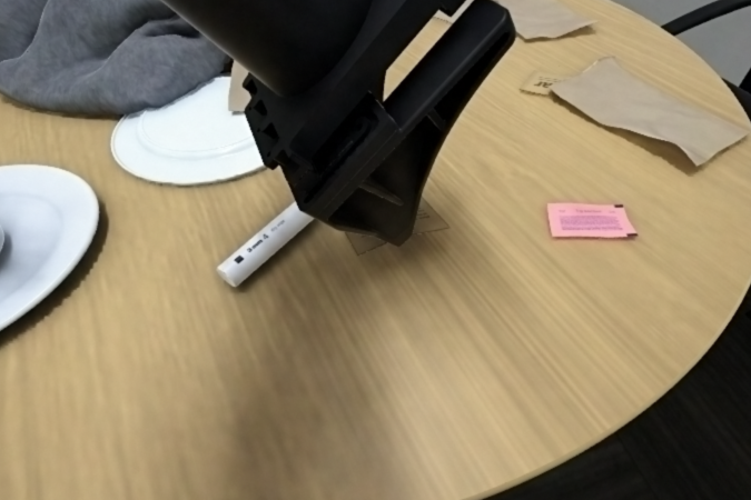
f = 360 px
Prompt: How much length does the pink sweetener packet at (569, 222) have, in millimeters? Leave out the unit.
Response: 59

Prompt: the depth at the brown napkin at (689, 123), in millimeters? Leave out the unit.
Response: 335

